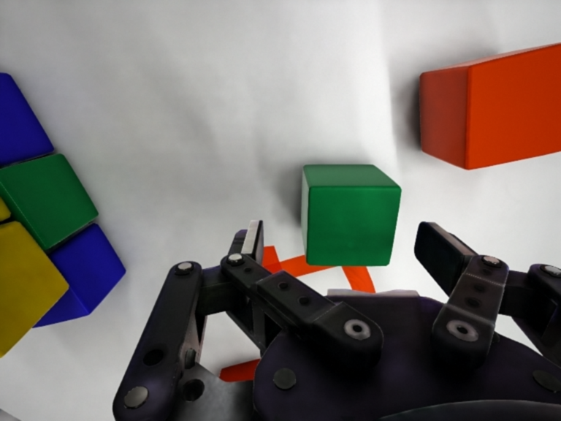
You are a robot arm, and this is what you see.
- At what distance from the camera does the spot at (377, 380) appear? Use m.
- 0.067 m
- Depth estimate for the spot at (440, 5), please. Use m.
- 0.157 m
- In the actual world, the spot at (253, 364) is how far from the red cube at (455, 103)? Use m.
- 0.256 m
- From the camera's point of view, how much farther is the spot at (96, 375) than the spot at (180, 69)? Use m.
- 0.108 m
